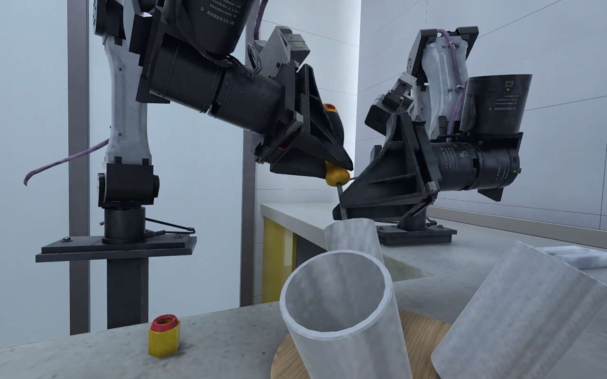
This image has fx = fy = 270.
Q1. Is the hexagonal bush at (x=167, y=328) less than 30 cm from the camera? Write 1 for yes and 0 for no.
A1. 1

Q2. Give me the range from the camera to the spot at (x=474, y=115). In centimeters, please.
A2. 28.4 cm

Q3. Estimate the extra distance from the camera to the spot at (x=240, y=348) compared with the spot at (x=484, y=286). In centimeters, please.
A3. 5.3 cm

